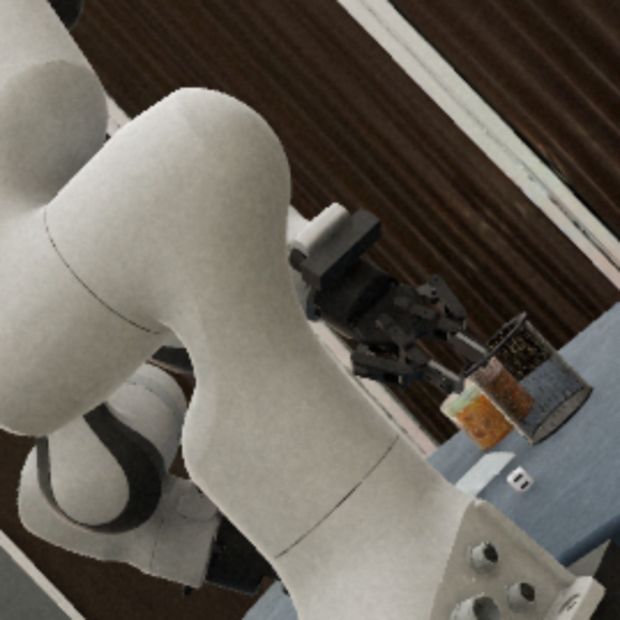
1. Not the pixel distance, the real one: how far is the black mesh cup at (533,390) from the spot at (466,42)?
~0.64 metres
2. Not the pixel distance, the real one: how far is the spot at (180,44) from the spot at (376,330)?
~0.82 metres
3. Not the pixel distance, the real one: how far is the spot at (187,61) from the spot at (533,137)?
~0.53 metres
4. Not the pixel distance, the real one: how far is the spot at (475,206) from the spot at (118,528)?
~0.92 metres
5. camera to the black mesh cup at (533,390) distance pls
~1.43 metres
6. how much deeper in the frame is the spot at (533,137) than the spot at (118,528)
~0.69 metres
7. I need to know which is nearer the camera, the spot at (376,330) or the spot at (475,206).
the spot at (376,330)
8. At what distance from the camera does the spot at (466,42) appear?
~1.93 metres
